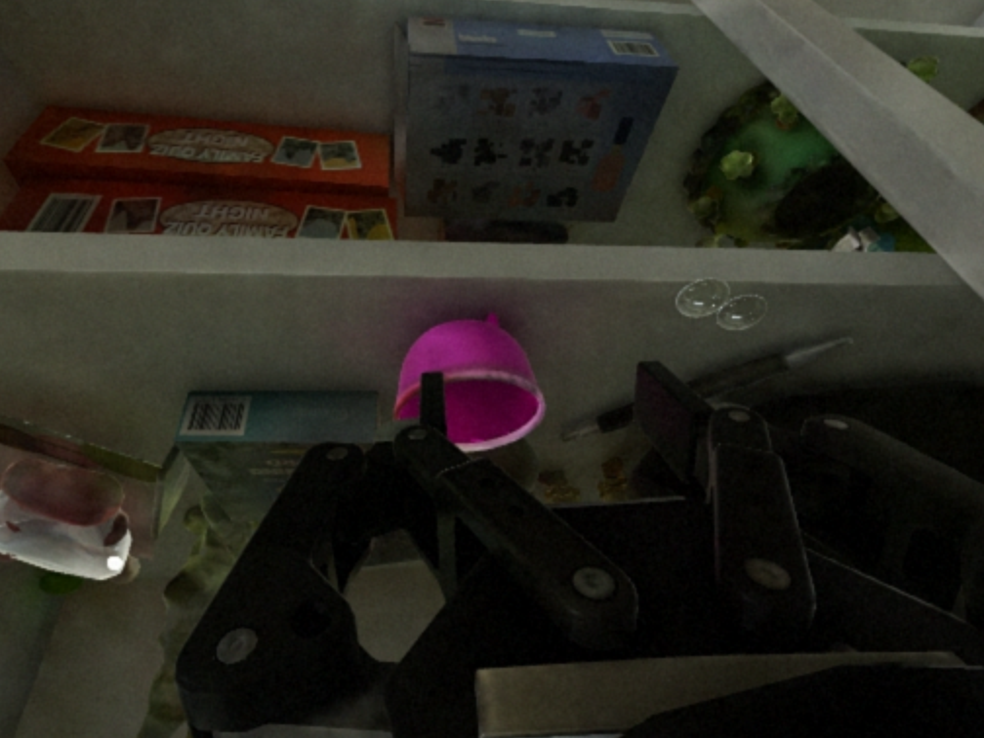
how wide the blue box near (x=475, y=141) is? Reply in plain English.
About 199mm across.

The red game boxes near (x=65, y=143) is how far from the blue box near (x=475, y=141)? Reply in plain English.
Best guess: 308mm.

